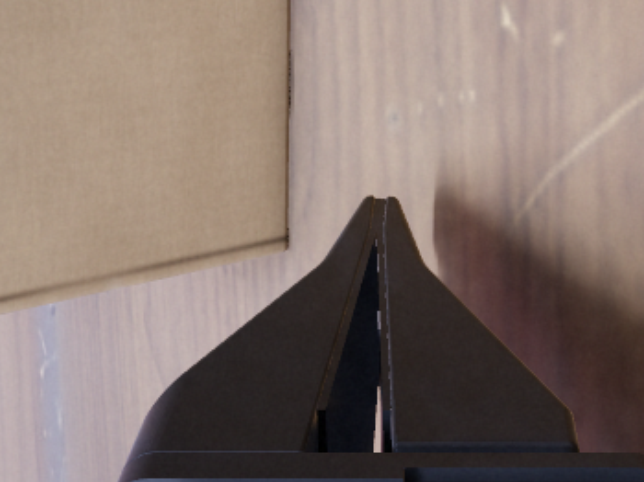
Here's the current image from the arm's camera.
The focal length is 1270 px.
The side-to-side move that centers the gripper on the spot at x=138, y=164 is 48 mm to the left.
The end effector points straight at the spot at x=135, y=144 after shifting 48 mm to the left and 5 mm up.
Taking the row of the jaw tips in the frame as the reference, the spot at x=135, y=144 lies above it.
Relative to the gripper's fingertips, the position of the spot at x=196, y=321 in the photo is lower.
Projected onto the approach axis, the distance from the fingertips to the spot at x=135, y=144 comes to 32 mm.
